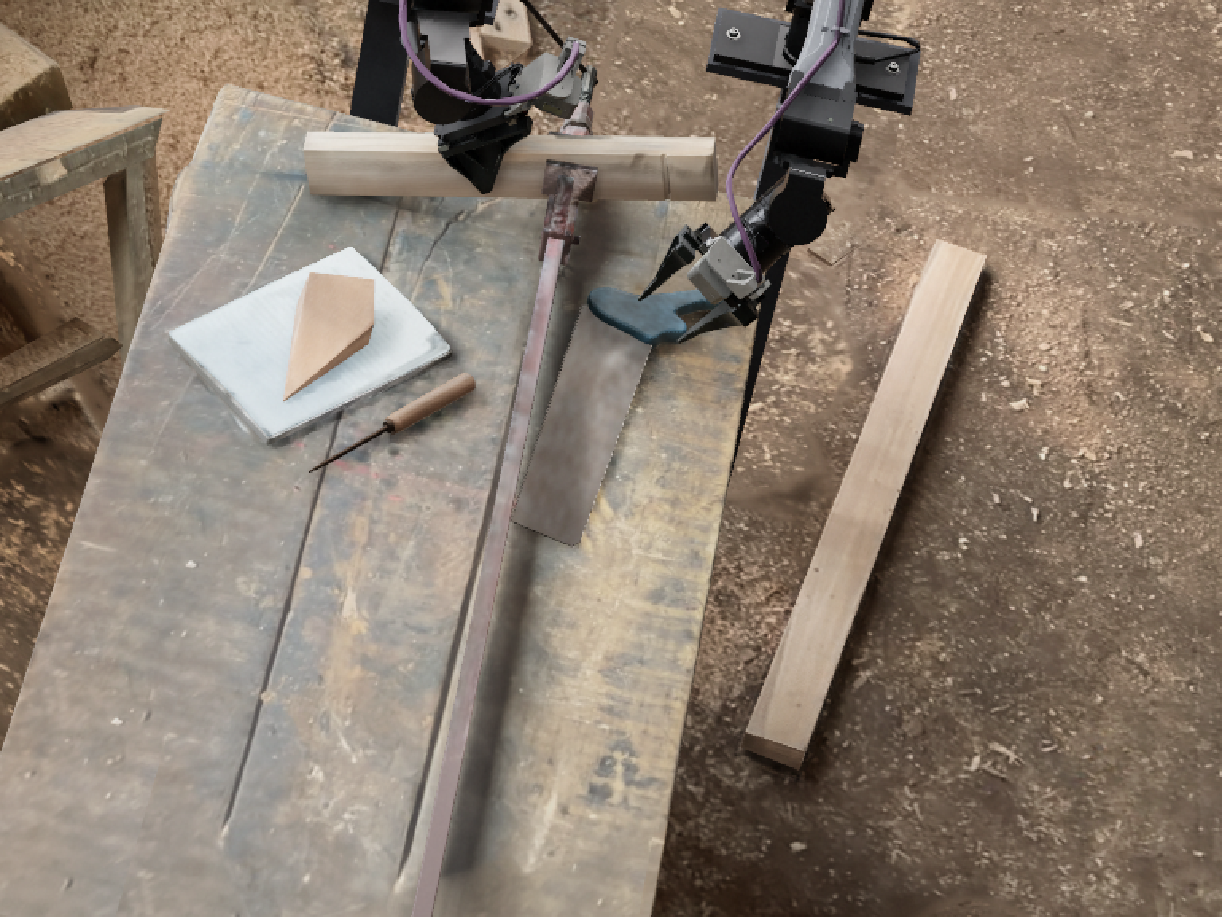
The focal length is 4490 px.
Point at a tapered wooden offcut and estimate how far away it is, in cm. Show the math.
Pixel: (326, 309)
Edges: (293, 335), (367, 345)
Size in the image = sqrt((367 - 293)^2 + (345 - 335)^2) = 75 px
Physical size ≈ 7.7 cm
Distance from the camera = focal length * physical size / size in the image = 4490 * 7.7 / 75 = 461.0 cm
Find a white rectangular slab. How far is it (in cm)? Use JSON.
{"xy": [252, 376], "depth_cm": 440.0}
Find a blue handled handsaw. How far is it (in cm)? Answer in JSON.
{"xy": [586, 430], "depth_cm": 442.5}
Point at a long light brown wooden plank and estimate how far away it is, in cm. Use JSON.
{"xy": [350, 167], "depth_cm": 457.5}
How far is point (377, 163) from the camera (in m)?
4.566
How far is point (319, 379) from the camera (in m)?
4.413
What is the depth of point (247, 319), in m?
4.456
